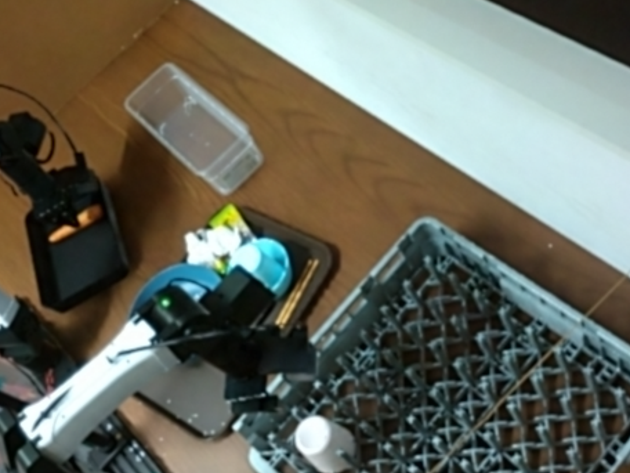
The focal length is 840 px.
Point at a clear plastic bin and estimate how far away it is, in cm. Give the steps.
Location: (223, 138)
Edges: (173, 153), (220, 102)
Size in the image = √((220 - 173)² + (153 - 102)²) = 69 px
True size ≈ 13.7 cm
Distance from the camera = focal length × true size / size in the image = 840 × 13.7 / 69 = 166.8 cm
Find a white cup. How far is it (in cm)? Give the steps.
Location: (321, 433)
Edges: (309, 459), (341, 427)
Size in the image = √((341 - 309)² + (459 - 427)²) = 45 px
True size ≈ 7.2 cm
Distance from the camera = focal length × true size / size in the image = 840 × 7.2 / 45 = 134.4 cm
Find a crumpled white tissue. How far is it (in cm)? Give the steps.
Location: (225, 238)
Edges: (205, 243), (240, 240)
Size in the image = √((240 - 205)² + (243 - 240)²) = 35 px
True size ≈ 6.5 cm
Distance from the camera = focal length × true size / size in the image = 840 × 6.5 / 35 = 156.0 cm
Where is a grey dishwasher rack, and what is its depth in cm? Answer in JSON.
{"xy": [550, 311], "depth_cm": 127.5}
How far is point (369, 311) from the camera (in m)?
1.391
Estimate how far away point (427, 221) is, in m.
1.370
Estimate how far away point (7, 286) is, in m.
1.759
